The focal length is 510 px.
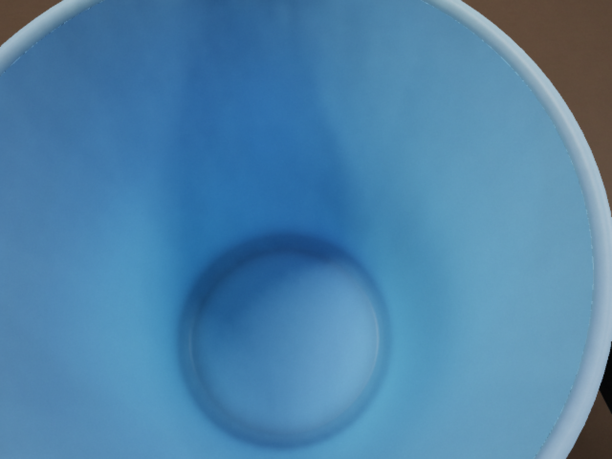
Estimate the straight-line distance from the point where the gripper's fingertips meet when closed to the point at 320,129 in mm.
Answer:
32

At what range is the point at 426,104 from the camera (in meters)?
0.078

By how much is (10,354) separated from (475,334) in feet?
0.210

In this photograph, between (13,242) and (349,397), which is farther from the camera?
(349,397)

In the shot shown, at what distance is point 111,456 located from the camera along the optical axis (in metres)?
0.069

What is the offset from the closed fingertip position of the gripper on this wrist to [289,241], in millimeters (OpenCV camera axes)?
(0, -2, 59)

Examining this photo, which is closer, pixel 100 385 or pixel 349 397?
pixel 100 385

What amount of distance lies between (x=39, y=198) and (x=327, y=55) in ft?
0.158

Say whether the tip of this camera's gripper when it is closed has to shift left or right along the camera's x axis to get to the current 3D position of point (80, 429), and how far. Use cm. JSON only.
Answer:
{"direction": "left", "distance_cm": 2.5}

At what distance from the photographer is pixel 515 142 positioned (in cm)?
6.6

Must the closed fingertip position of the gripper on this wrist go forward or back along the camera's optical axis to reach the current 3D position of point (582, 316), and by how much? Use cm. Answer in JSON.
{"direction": "back", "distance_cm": 2.4}

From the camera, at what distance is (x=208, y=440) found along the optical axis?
10.4 centimetres

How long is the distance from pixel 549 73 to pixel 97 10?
0.144 metres

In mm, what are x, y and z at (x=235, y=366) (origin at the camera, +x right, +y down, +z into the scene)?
(-17, 34, 126)

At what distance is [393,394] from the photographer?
0.106 m

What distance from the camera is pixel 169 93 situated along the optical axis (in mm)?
84

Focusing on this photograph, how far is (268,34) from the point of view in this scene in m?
0.079

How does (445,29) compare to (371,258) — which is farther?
(371,258)

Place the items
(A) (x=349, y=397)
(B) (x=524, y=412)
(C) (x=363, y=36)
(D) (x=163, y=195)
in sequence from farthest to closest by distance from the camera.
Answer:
1. (A) (x=349, y=397)
2. (D) (x=163, y=195)
3. (C) (x=363, y=36)
4. (B) (x=524, y=412)

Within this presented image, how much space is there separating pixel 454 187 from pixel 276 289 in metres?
0.063

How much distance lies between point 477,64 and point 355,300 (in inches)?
3.03

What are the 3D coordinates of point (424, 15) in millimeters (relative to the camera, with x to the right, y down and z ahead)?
(16, -28, 68)

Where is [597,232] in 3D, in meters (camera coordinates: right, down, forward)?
(0.030, 0.000, 0.054)

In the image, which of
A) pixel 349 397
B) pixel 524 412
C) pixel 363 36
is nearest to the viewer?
pixel 524 412

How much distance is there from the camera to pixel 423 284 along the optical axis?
4.06 inches

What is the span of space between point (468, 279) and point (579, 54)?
0.399 ft

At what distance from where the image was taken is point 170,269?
11.6 cm
